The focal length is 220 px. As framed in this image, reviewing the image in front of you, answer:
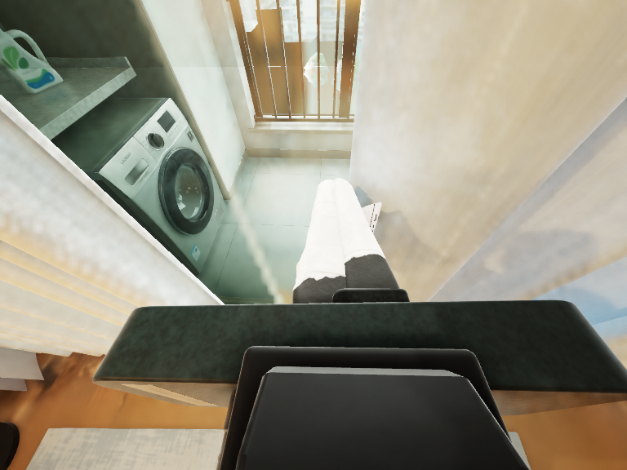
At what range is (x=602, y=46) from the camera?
0.206ft

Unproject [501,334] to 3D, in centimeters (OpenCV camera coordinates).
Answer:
(3.8, 2.0, 4.5)

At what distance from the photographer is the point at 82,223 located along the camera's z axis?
0.863 feet

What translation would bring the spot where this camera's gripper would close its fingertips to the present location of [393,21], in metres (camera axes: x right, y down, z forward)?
(0.014, -0.043, -0.049)

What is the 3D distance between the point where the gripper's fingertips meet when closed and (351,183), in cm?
3.0

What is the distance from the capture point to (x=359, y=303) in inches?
2.02

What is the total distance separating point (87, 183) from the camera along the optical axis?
0.245 metres

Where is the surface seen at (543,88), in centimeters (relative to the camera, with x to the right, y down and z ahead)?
(7.1, -4.6, 7.0)

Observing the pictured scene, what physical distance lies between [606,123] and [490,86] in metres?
0.131

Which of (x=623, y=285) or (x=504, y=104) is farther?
(x=623, y=285)

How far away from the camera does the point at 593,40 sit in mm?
61

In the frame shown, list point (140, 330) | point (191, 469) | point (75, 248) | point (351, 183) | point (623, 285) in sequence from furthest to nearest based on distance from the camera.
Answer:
1. point (191, 469)
2. point (623, 285)
3. point (75, 248)
4. point (351, 183)
5. point (140, 330)

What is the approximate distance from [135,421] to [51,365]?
0.603m

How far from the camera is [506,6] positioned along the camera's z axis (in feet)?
0.187

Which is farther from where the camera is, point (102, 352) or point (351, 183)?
point (102, 352)

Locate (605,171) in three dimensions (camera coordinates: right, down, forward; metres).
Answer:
(0.190, -0.041, 0.146)

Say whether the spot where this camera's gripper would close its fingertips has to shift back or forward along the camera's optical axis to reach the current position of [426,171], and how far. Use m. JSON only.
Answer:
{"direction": "back", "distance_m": 0.024}

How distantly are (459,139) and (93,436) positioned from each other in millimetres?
1677

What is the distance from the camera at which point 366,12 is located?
0.088 meters

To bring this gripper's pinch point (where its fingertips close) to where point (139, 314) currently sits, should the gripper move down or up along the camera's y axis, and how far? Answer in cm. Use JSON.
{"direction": "down", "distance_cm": 4.4}

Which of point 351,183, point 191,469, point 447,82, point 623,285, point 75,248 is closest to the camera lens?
point 447,82

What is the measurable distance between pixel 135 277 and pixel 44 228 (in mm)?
126

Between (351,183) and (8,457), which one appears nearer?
(351,183)

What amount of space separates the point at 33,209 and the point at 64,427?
1.500 m

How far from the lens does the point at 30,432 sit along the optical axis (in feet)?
3.364

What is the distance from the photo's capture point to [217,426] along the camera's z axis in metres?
1.021
